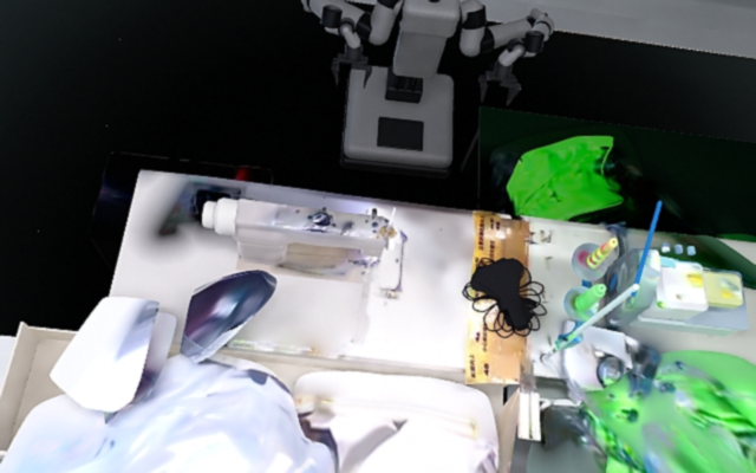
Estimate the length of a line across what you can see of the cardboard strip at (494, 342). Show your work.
True size ≈ 18.6 cm
Endpoints: (466, 342), (526, 344)
Size in the image = sqrt((526 - 466)^2 + (344 - 342)^2) = 60 px
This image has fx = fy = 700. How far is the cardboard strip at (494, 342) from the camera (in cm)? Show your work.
Distance = focal length * true size / size in the image = 700 * 18.6 / 60 = 217.0 cm
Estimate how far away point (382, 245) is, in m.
1.989
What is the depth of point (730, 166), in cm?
286.6
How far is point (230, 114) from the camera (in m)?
3.204
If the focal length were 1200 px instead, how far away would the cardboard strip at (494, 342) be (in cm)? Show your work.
Distance = focal length * true size / size in the image = 1200 * 18.6 / 60 = 372.0 cm
